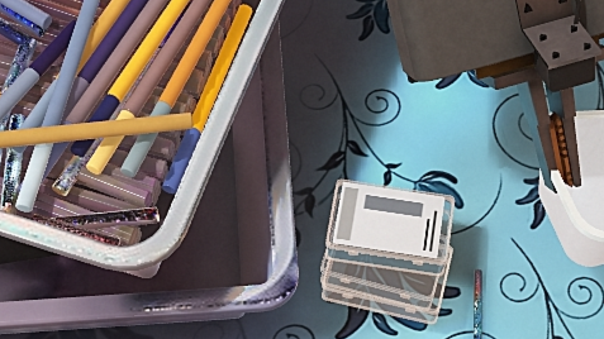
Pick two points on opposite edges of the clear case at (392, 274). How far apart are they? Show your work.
True size ≈ 6.7 cm
Opposite edges: (328, 260), (444, 286)
Size in the image = √((444 − 328)² + (286 − 260)²) = 119 px
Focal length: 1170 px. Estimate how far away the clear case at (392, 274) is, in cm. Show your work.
Depth = focal length × true size ÷ size in the image = 1170 × 6.7 ÷ 119 = 65.9 cm
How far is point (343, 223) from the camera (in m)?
0.648
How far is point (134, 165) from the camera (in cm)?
59.4
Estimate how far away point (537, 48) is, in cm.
56.0
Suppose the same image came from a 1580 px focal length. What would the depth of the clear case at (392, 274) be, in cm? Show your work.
Depth = focal length × true size ÷ size in the image = 1580 × 6.7 ÷ 119 = 89.0 cm
